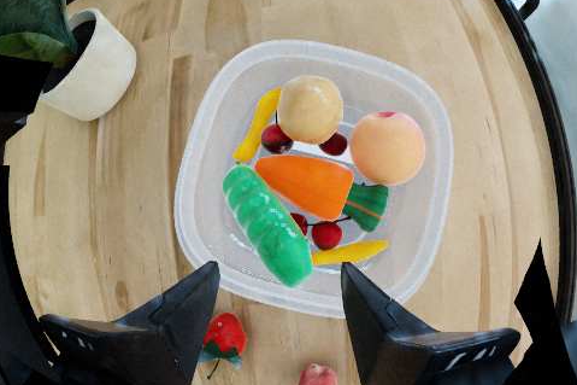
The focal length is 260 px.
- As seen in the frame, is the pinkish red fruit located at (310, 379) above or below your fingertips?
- below
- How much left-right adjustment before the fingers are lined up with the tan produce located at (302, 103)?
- right 11 millimeters
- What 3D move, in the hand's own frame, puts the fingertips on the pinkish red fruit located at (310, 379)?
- right 17 millimeters, then down 112 millimeters, then forward 8 millimeters
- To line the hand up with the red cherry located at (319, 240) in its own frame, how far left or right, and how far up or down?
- right 23 millimeters, then down 17 millimeters
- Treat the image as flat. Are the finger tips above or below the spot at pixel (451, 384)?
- above
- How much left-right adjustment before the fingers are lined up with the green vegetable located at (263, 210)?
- left 12 millimeters
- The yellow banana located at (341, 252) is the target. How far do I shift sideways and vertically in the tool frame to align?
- right 38 millimeters, then down 27 millimeters
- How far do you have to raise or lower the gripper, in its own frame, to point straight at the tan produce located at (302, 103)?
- up 72 millimeters
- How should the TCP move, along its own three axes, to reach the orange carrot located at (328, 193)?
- right 26 millimeters, then up 19 millimeters, then forward 52 millimeters
